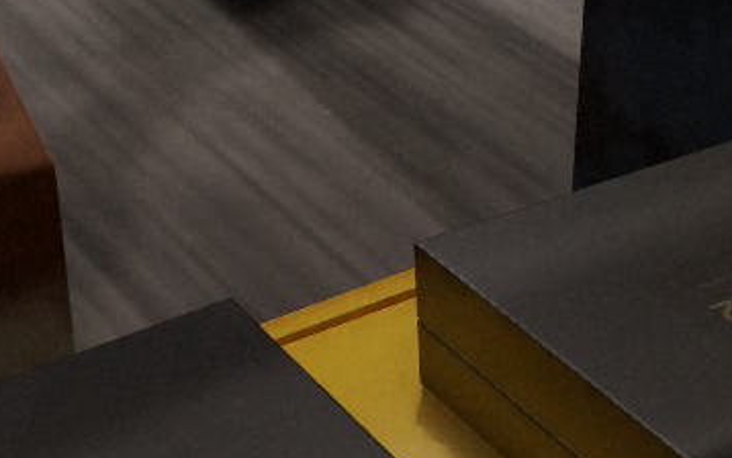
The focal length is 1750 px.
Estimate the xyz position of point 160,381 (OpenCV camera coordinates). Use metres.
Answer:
(-0.044, 0.032, 0.370)

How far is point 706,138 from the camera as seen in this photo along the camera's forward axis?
2.516 feet

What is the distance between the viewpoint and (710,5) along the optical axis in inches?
29.10

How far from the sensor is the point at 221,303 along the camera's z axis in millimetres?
395

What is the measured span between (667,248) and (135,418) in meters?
0.13

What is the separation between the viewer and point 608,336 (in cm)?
38.3

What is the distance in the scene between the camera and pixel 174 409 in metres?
0.36

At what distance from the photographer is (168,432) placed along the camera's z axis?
35.6 cm

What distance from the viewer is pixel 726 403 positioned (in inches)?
14.28

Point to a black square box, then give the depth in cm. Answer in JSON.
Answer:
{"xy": [685, 393], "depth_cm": 36.6}

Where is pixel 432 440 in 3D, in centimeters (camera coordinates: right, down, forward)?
(1.6, 5.0, 42.1)

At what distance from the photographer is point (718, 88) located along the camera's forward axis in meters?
0.75

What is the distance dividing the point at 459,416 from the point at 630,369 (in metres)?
0.06
